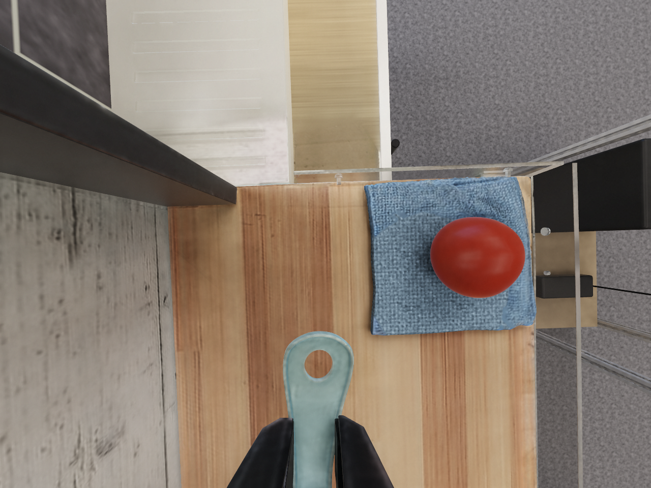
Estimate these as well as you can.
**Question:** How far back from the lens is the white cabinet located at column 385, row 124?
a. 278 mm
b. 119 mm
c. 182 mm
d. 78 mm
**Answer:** a

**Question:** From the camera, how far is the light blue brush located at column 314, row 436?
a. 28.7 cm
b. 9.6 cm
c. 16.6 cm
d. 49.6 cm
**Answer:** b

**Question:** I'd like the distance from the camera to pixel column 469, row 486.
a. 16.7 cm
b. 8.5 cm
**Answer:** a

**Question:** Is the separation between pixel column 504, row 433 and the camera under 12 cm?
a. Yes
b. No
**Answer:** b

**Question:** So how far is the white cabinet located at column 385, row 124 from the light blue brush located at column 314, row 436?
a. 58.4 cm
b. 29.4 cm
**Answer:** b

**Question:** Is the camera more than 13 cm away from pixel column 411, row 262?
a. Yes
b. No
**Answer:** a

